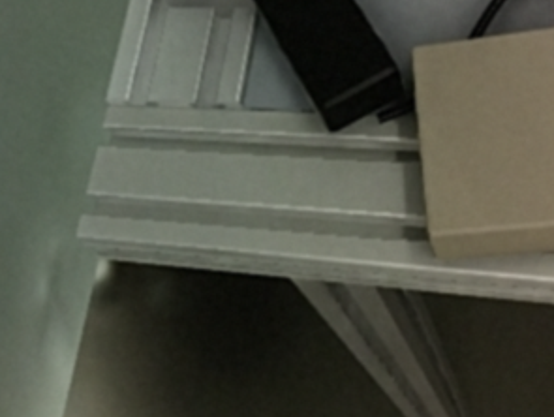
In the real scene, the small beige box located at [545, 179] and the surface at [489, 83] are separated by 39 mm, point to point.
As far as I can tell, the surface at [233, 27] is 383 mm from the camera.
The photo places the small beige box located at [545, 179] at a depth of 306 mm.
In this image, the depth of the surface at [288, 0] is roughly 360 mm.
